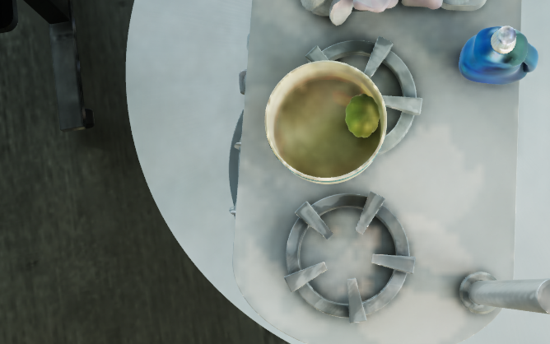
Q1. Please tell me the depth of the green vegetable seen at (361,111) as seen from the camera.
A. 97.7 cm
B. 59.6 cm
A1. A

Q2. depth of the blue bottle seen at (502,65)
A. 95.3 cm
B. 185.4 cm
A2. A

Q3. Estimate depth: the cream pot seen at (323,151).
A. 101.5 cm
B. 165.0 cm
A3. A

Q4. Does the spot at pixel (272,31) fall at a range of less than 50 cm from the camera?
A. No
B. Yes
A4. A

Q5. i need the depth for the spot at pixel (321,283)
A. 102.6 cm
B. 212.0 cm
C. 49.7 cm
D. 437.8 cm
A5. A

Q6. Give me the range from the camera to the spot at pixel (263,60).
A. 106.2 cm
B. 179.3 cm
A6. A

Q7. How far does the spot at pixel (501,90) lie from the point of view of this shot?
A. 25.8 cm
B. 103.7 cm
C. 208.1 cm
D. 51.7 cm
A7. B

Q8. How far apart are the spot at pixel (263,60) and the cream pot seen at (323,151) in real space, point to point?
A. 45.5 cm
B. 12.9 cm
C. 29.9 cm
D. 19.6 cm
A8. B

